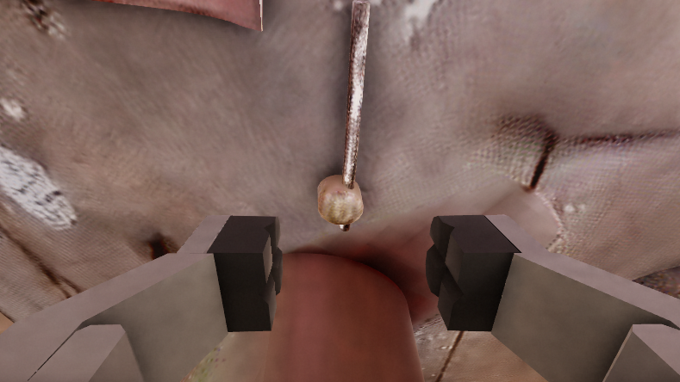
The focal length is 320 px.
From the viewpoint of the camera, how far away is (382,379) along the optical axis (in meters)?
0.118

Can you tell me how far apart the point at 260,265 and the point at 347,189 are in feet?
0.220

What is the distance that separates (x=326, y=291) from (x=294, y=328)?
0.022 metres

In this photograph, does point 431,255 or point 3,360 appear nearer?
point 3,360

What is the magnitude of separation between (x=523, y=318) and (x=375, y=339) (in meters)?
0.088

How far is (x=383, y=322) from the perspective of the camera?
0.140 m

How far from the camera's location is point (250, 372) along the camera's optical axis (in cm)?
11.1

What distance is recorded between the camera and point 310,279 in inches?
5.61

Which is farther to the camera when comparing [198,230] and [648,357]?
[198,230]

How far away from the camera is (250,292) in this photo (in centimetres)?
5.5

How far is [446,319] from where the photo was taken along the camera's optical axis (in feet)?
0.197

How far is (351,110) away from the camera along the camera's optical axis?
103 mm

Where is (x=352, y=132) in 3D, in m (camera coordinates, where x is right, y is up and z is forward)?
(0.004, 0.019, 0.106)

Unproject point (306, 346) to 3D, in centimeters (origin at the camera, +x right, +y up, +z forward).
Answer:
(-1.3, -6.0, 11.8)

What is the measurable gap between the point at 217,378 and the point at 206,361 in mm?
12

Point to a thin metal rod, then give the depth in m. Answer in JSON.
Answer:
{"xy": [337, 199], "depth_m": 0.115}

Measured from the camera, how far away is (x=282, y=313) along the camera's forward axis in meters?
0.128
